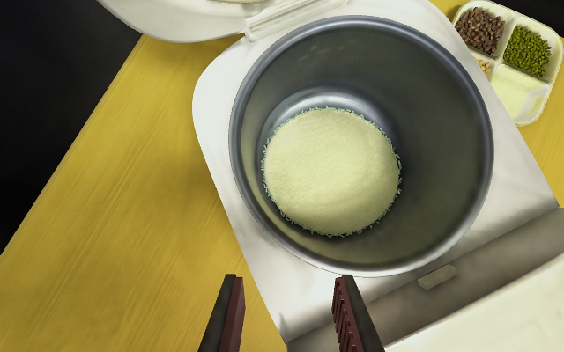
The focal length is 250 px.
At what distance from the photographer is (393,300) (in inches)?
6.72

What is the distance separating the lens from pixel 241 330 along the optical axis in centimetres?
9.7

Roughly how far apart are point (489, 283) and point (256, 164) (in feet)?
0.739

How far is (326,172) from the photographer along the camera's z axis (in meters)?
0.287

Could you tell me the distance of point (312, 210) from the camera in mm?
283

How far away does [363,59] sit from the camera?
0.244 metres

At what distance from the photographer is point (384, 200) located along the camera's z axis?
0.286 meters

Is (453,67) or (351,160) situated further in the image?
(351,160)

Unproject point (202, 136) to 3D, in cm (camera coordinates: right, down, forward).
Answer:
(-6.3, -3.1, 19.3)

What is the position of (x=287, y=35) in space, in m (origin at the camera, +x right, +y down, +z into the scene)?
(0.005, -0.114, 0.199)

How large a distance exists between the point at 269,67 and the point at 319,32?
0.051 metres

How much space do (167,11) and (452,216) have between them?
24.0 cm

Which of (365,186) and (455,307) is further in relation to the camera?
(365,186)

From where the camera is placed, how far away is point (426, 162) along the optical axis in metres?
0.263

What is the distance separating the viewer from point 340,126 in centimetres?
29.9

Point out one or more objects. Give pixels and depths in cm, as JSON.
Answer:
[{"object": "dark grey inner pot", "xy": [418, 120], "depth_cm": 26.3}, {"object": "white divided dish", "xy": [524, 91], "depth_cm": 35.9}, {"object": "rice", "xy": [314, 189], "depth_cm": 28.5}]

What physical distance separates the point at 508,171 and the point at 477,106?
5.6 centimetres
